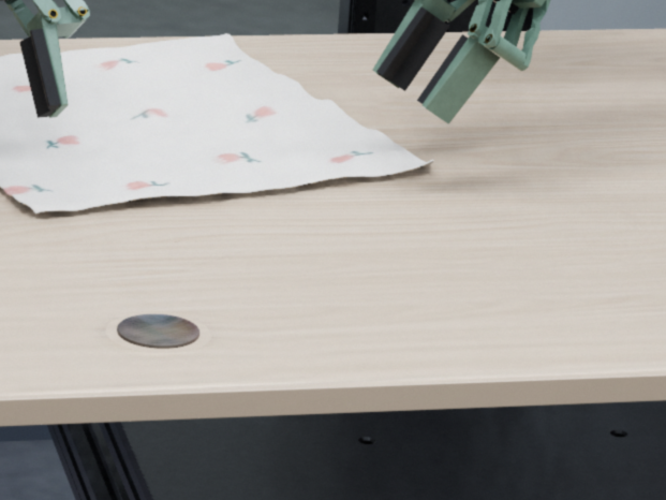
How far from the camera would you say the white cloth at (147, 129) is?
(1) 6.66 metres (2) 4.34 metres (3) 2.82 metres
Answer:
3
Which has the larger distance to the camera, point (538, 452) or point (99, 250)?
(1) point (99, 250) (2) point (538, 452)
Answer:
2
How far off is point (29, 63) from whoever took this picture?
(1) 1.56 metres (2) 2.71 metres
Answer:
2
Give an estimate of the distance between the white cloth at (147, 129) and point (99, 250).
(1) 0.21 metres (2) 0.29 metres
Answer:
1
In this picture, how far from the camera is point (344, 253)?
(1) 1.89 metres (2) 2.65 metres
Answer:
2
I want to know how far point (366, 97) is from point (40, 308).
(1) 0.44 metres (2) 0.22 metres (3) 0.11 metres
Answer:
1
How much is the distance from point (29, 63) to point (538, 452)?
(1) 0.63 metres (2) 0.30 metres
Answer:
1
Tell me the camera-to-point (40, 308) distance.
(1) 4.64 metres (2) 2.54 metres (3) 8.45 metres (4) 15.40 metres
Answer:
2
